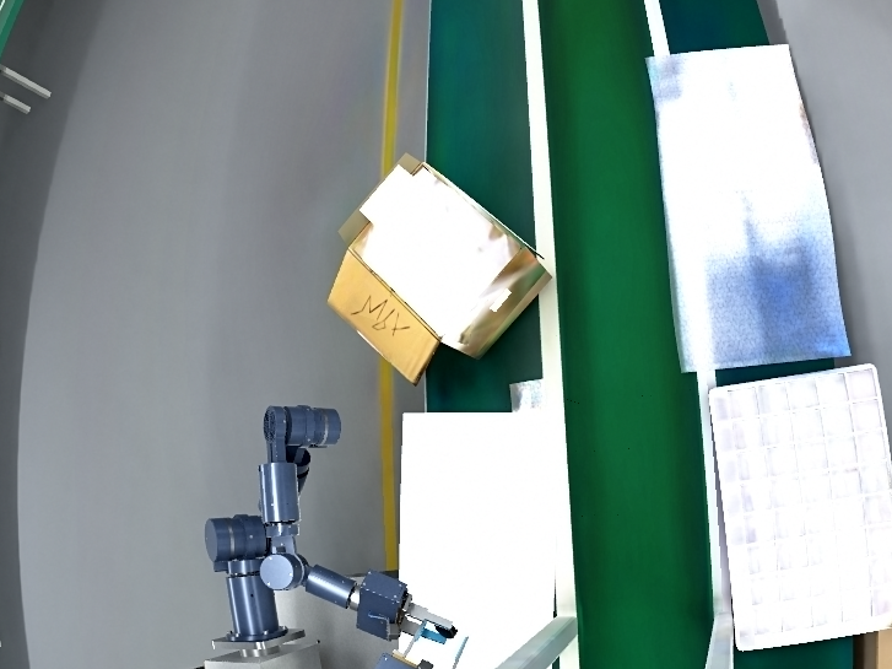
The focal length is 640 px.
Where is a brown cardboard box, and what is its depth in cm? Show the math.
Position in the image: (360, 295)
Edges: (366, 341), (484, 209)
Size in pixels = sqrt((484 - 366)^2 + (341 - 209)^2) = 177 px
Actual size: about 33.5 cm
Depth = focal length * actual size / size in pixels = 640 * 33.5 / 177 = 121.1 cm
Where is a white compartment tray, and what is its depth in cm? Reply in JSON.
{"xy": [833, 440], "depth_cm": 105.0}
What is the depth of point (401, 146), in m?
2.204
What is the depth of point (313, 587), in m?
1.084
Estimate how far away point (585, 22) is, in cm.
134.4
